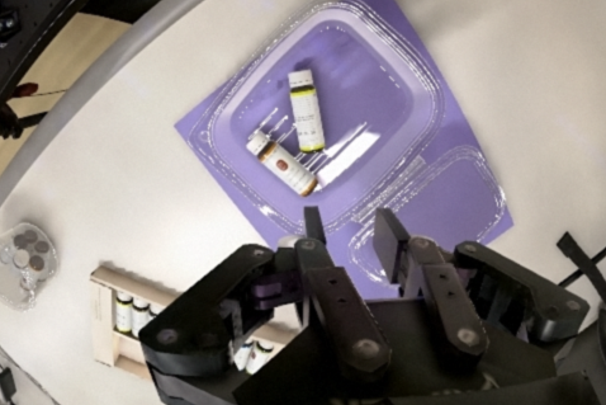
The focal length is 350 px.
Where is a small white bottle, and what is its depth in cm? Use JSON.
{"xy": [303, 114], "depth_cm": 31.1}
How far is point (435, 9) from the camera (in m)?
0.30
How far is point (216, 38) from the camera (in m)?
0.31
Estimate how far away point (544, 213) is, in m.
0.38
